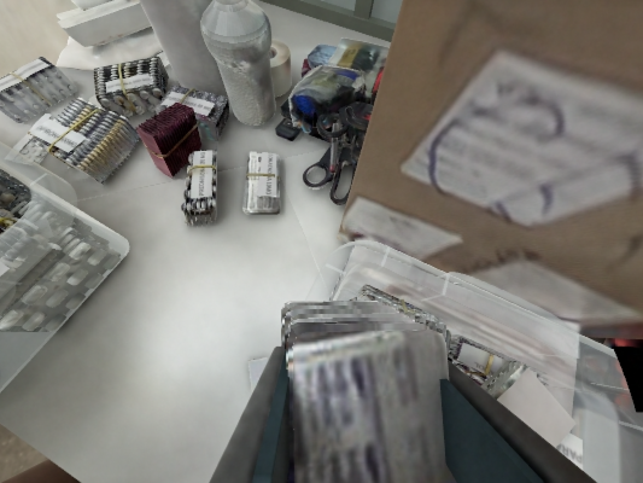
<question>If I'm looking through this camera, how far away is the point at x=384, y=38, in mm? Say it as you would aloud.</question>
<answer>Four hundred fifty-one millimetres</answer>
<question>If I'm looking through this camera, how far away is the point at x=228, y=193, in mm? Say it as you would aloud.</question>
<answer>Three hundred nine millimetres</answer>
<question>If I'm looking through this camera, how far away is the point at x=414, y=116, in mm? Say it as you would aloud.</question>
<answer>One hundred twenty-one millimetres</answer>
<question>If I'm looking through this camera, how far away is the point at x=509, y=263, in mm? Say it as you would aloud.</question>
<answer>One hundred ninety-seven millimetres</answer>
